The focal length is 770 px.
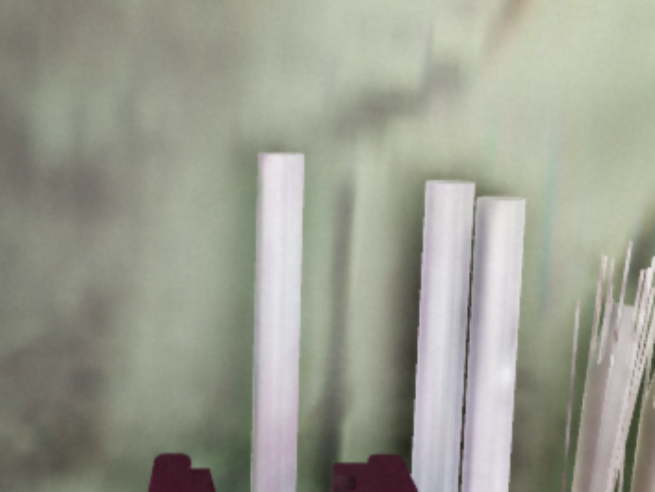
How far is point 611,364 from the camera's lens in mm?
87

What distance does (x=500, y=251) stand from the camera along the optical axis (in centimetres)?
8.3

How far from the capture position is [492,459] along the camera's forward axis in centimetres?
8.7

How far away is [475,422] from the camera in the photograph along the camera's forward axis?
0.285 ft

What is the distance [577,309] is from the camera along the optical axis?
0.09 meters

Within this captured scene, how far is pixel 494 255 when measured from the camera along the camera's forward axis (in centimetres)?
8.3

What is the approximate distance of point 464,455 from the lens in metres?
0.09
